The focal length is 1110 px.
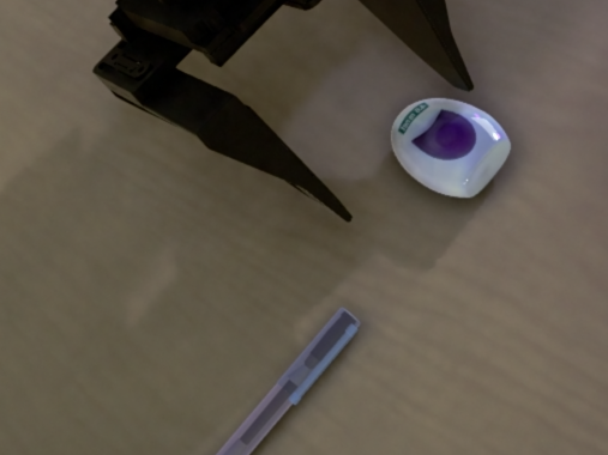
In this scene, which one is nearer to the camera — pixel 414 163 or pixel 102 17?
pixel 414 163

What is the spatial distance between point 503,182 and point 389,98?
0.07 metres

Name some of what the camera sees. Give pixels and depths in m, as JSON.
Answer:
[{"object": "thin pen", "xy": [280, 402], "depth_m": 0.448}]

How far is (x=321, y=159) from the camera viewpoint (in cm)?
50.2

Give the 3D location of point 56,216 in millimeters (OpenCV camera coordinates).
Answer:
(-120, -6, 539)

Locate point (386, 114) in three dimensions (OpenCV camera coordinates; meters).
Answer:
(0.037, -0.051, 0.500)

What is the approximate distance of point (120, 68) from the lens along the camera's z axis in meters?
0.46

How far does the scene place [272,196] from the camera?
50.2 cm

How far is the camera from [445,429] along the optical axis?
16.93 inches

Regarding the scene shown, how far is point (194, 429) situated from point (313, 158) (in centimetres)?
13.2

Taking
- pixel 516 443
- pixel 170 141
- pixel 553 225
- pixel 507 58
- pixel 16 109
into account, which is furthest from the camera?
pixel 16 109

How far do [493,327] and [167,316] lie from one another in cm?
14.6

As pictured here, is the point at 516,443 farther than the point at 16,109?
No

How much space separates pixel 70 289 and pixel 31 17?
17.1 centimetres

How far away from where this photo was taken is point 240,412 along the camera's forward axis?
46.2cm

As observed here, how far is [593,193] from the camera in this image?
451 millimetres

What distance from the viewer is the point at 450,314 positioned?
1.475 ft

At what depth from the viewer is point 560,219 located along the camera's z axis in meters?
0.45
